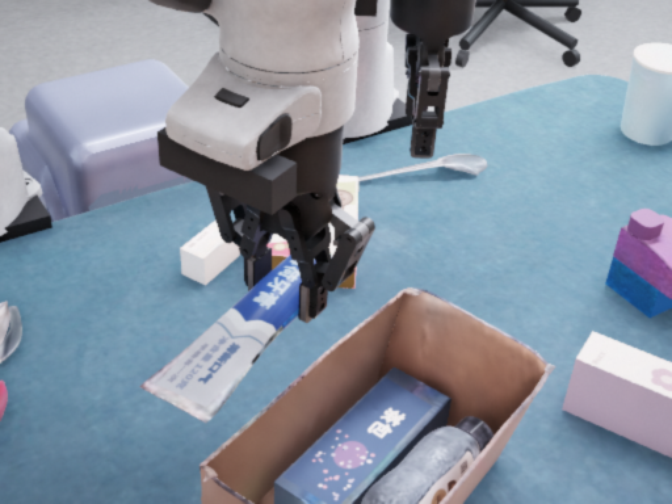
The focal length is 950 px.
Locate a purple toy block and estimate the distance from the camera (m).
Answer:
(643, 290), 0.977 m

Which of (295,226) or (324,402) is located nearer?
(295,226)

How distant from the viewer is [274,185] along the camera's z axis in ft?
1.85

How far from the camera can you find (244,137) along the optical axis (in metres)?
0.55

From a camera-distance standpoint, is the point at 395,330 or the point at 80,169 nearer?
the point at 395,330

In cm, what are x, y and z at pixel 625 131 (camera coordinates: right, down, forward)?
(38.7, -16.1, 127.2)

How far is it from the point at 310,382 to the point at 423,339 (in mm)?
130

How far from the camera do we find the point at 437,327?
2.661 feet

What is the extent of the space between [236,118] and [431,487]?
33.1cm

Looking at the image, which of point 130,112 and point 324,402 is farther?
point 130,112

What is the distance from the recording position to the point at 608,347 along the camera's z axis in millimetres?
849

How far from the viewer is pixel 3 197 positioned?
40.29 inches

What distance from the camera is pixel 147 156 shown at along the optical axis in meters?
1.19

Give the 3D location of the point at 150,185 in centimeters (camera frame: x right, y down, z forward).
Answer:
(-23.7, -8.5, 121.5)

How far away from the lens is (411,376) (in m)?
0.85

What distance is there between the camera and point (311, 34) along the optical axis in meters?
0.56

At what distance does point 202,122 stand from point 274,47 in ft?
0.20

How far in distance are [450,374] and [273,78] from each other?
0.35 metres
